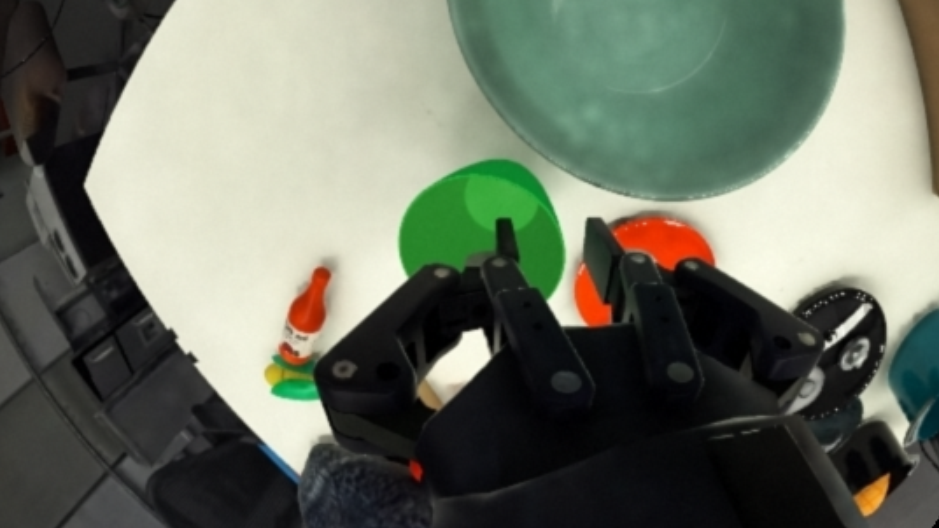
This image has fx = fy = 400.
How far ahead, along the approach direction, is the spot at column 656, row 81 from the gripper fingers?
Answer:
The spot at column 656, row 81 is 4.9 centimetres ahead.
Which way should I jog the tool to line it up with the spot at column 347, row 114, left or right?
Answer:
Left for the spot at column 347, row 114.
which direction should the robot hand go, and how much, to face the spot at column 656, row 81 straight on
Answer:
6.5 centimetres to the right and 6.8 centimetres up, then it's aligned.
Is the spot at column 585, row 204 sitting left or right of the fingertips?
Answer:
Pretty sure it's right.
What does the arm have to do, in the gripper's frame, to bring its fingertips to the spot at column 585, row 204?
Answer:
The hand-frame displacement from the fingertips to the spot at column 585, row 204 is 3.7 centimetres to the right, 1.2 centimetres down and 7.1 centimetres forward.
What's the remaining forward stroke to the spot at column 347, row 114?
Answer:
Roughly 10.1 centimetres ahead of the tips.
